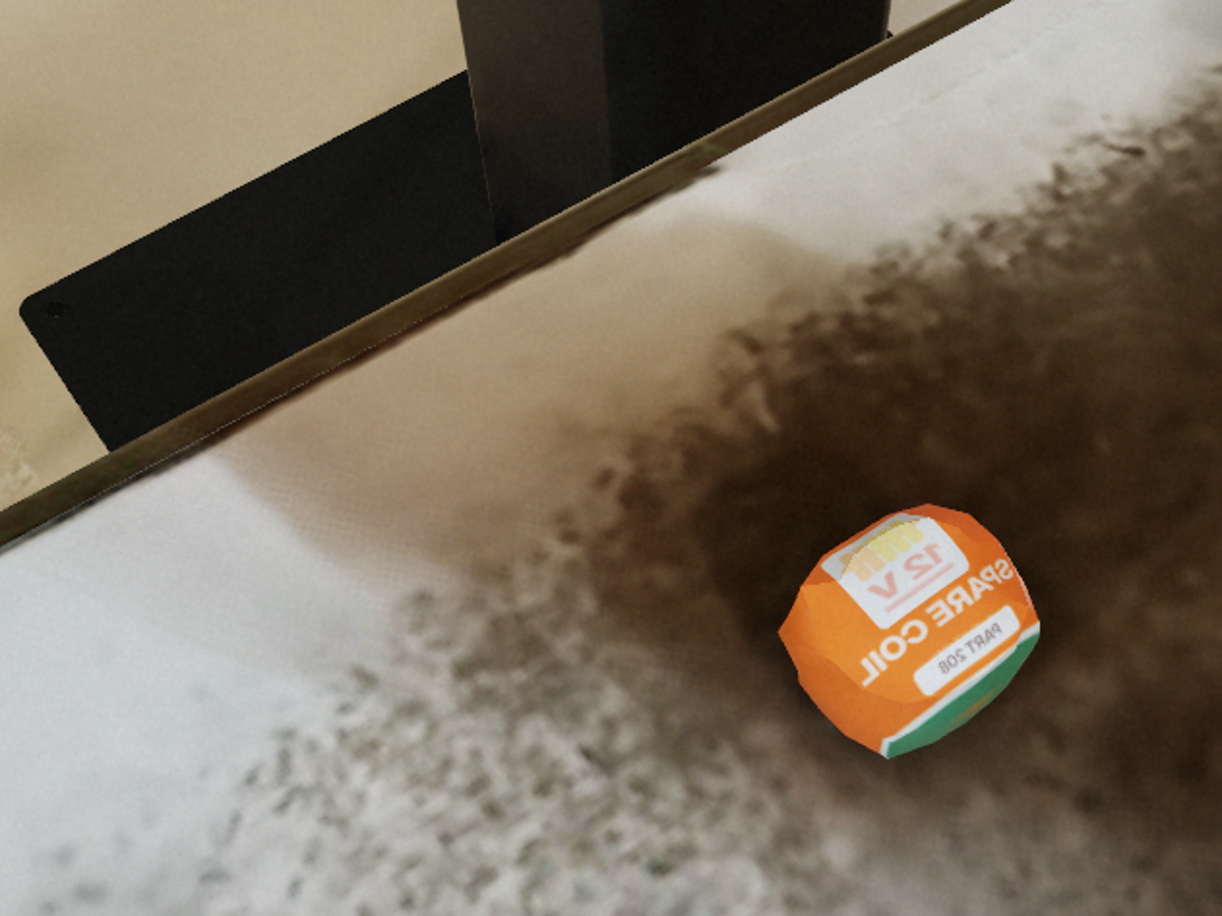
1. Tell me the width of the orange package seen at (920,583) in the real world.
3.6 centimetres
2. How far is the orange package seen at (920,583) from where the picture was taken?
22.7 centimetres
